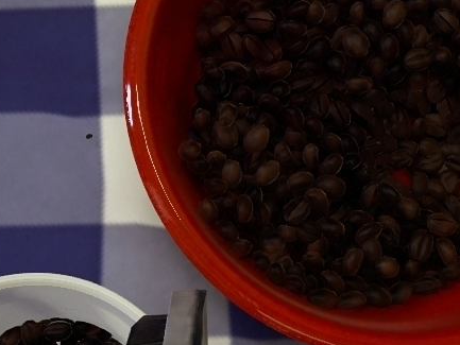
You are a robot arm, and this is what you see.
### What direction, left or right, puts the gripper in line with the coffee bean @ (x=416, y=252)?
right

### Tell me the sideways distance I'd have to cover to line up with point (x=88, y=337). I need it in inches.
left: 3.2 inches

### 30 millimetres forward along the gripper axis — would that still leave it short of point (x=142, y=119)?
yes

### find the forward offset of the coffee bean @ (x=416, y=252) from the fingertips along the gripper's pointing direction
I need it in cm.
approx. 9.7 centimetres

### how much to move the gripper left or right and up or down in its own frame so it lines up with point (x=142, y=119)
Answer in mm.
left: 61 millimetres, then up: 19 millimetres

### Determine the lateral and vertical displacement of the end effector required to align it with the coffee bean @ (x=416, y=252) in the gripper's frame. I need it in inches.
right: 1.0 inches, then down: 1.1 inches

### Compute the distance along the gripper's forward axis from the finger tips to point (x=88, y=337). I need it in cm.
approx. 8.3 centimetres

